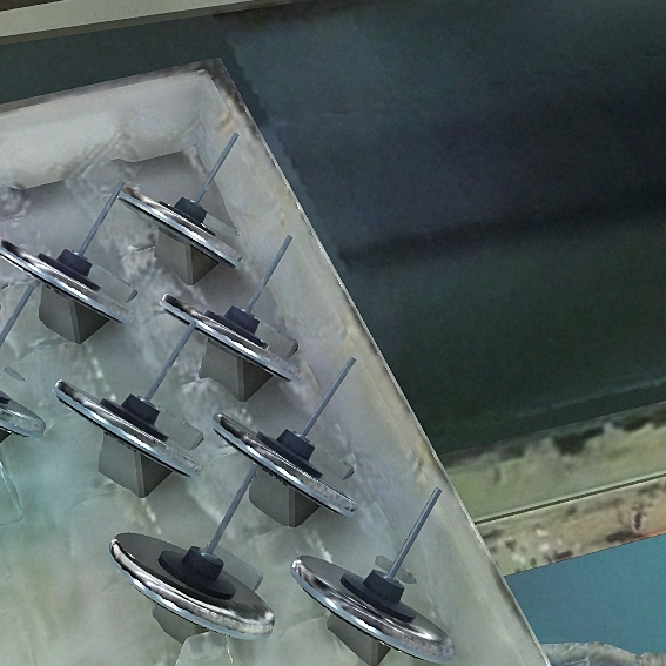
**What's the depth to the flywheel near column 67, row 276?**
Roughly 32.4cm

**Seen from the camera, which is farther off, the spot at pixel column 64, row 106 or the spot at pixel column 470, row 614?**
The spot at pixel column 64, row 106

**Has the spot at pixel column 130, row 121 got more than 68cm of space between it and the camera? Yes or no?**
No

